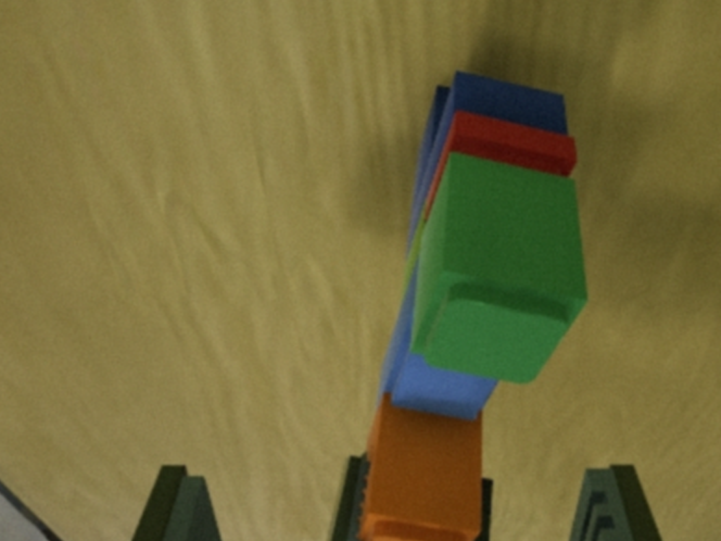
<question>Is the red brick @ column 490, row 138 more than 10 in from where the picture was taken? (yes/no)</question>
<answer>No</answer>
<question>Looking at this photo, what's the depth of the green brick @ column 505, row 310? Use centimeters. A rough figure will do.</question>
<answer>About 14 cm</answer>
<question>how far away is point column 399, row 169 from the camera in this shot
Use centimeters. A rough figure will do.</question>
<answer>About 28 cm</answer>
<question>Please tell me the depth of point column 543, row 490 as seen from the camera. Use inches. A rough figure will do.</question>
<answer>About 19 in</answer>
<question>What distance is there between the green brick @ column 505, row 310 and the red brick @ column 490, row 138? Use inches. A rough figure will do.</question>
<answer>About 2 in</answer>
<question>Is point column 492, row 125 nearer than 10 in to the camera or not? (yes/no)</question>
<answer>Yes</answer>
